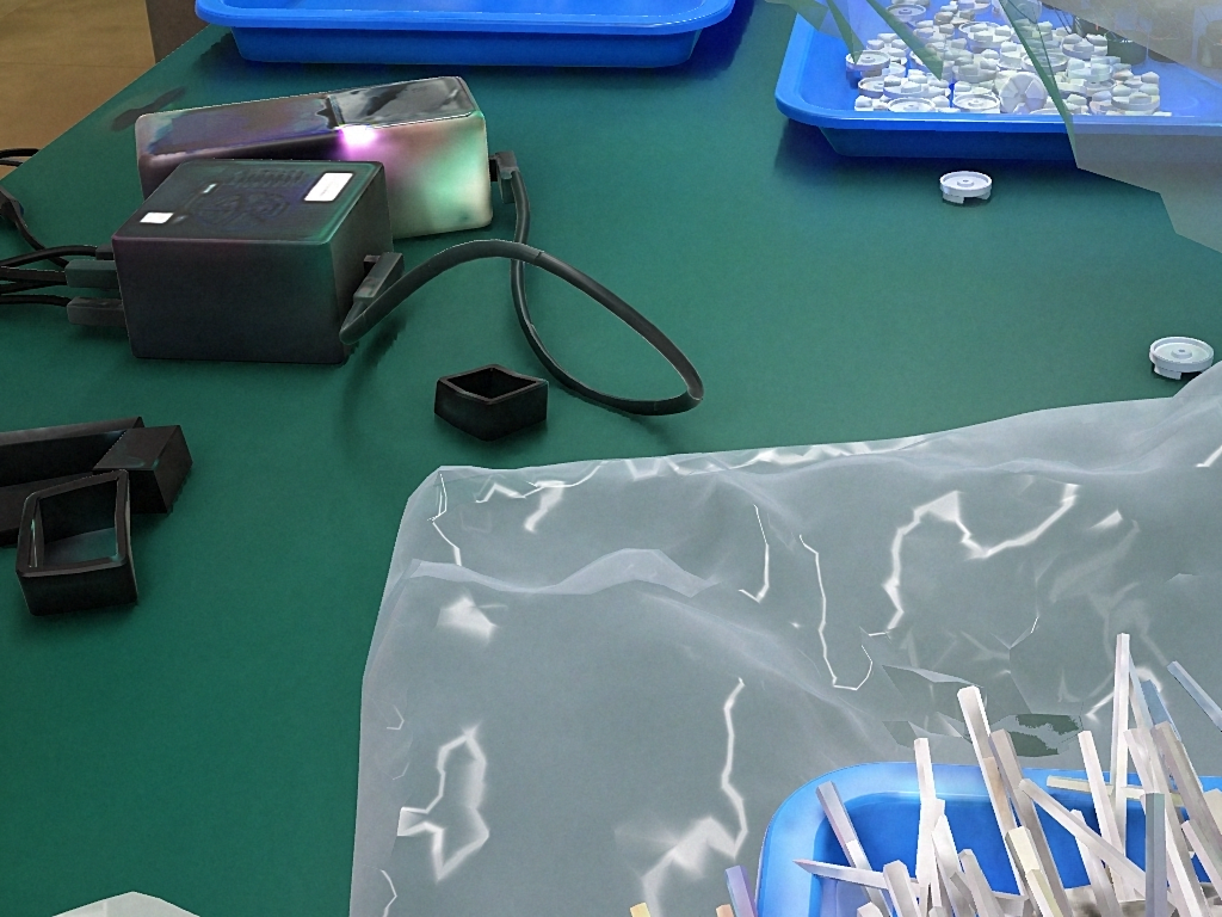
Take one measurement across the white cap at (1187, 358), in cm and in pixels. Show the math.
Physical span ≈ 2.0 cm
Edges: (1150, 358), (1213, 358)
Apparent span = 1213 − 1150 = 63 px
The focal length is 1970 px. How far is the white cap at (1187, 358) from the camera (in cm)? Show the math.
Distance = focal length × physical span / apparent span = 1970 × 2.0 / 63 = 62.5 cm
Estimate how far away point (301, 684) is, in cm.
51.5
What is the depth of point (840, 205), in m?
0.78
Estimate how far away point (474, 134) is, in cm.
75.3
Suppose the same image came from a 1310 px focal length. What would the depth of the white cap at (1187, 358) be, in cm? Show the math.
Distance = focal length × physical span / apparent span = 1310 × 2.0 / 63 = 41.6 cm
